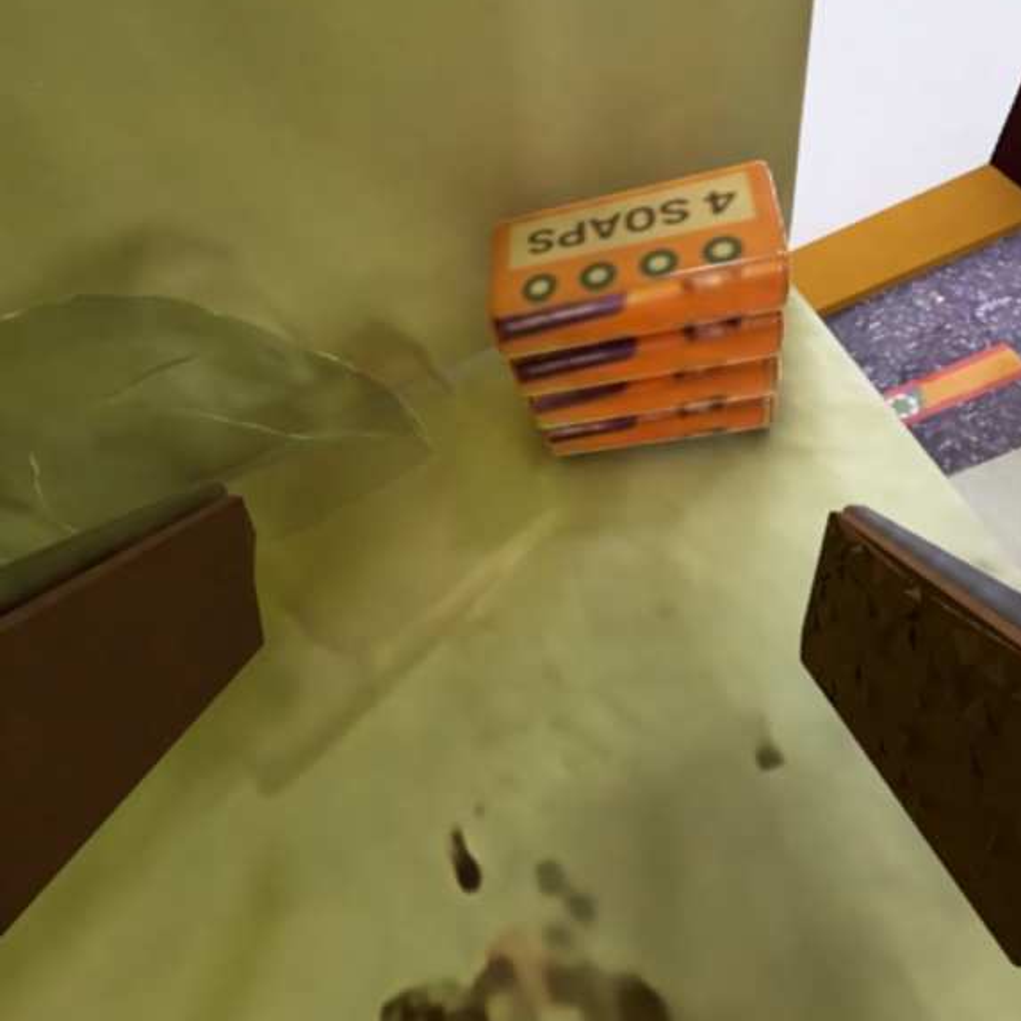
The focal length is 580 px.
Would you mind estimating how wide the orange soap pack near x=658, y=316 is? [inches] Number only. 2.7
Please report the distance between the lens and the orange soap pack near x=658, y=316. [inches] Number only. 5.2
